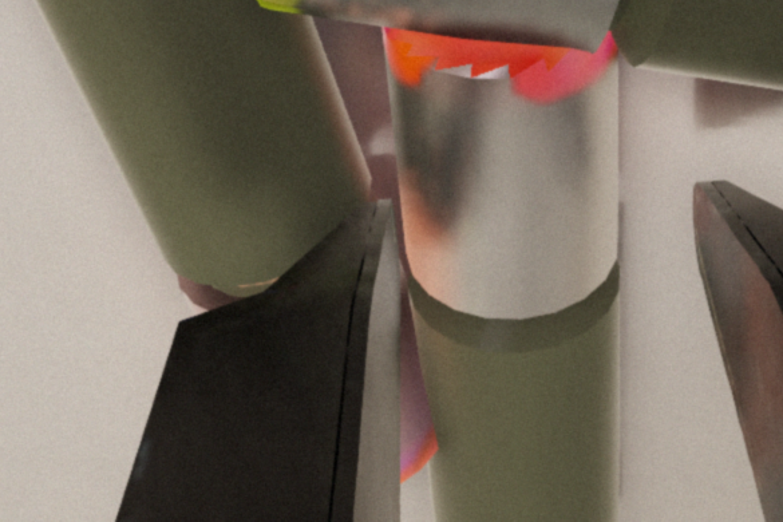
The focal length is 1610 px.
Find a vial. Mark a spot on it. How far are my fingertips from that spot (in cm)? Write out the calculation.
Where the fingertips would meet: at (544, 220), depth ≈ 13.9 cm
Vial: at (548, 273), depth ≈ 13.8 cm
Ahead = object depth - fingertip depth = 13.8 - 13.9 = -0.1 cm
Right of the fingertips ≈ 0.0 cm
Down from the fingertips ≈ 0.4 cm
Distance = √(ahead² + right² + down²) = √((-0.1)² + 0.0² + 0.4²) = 0.4 cm
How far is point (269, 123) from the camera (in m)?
0.13
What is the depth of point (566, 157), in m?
0.13
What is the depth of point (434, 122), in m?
0.13
